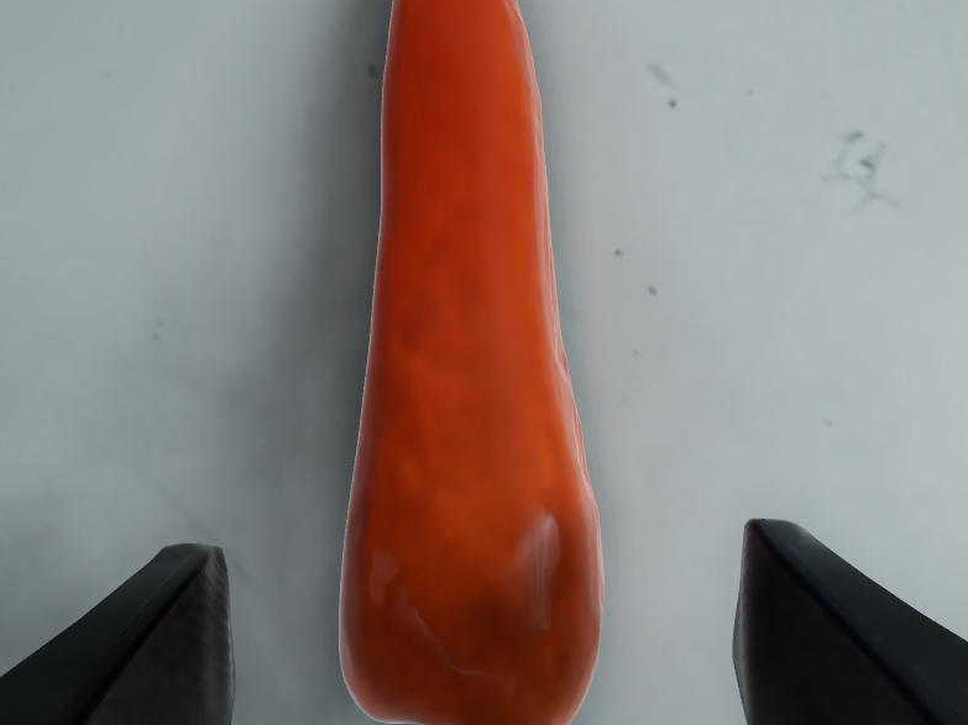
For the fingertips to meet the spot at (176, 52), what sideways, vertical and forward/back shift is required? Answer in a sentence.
To land the fingertips on the spot at (176, 52), translate the gripper 0.054 metres left, 0.060 metres up and 0.076 metres forward.
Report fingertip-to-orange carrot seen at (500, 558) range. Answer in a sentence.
Right now, the orange carrot seen at (500, 558) is 0.006 metres from the gripper tips.
